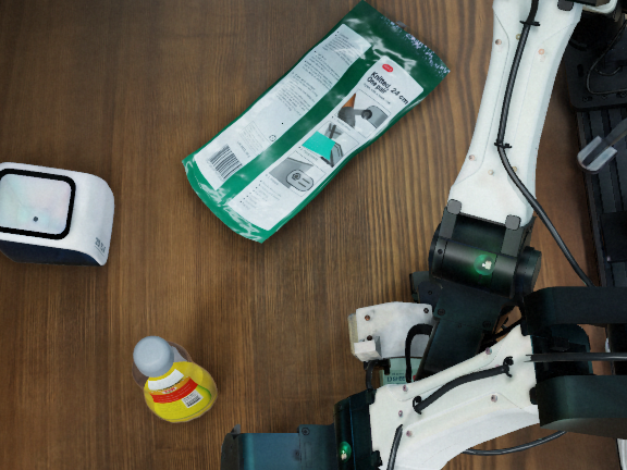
The clear bottle at <171, 399> lies at a distance from the green white package at <298, 127> of about 0.35 metres.
The spot at pixel <82, 126> lies at a distance from the white barcode scanner at <16, 199> of about 0.13 metres.
The spot at pixel <51, 412> lies at a distance from the spot at pixel <68, 446> of about 0.04 metres.
The spot at pixel <25, 392> lies at a distance from the spot at pixel <231, 338> of about 0.22 metres.
The spot at pixel <188, 109> lies at a distance from the spot at pixel <102, 440> of about 0.38 metres.
Relative to the camera, the green white package at <298, 127> sits at a depth of 1.47 metres.
The image puts the clear bottle at <171, 399> at a depth of 1.29 metres.
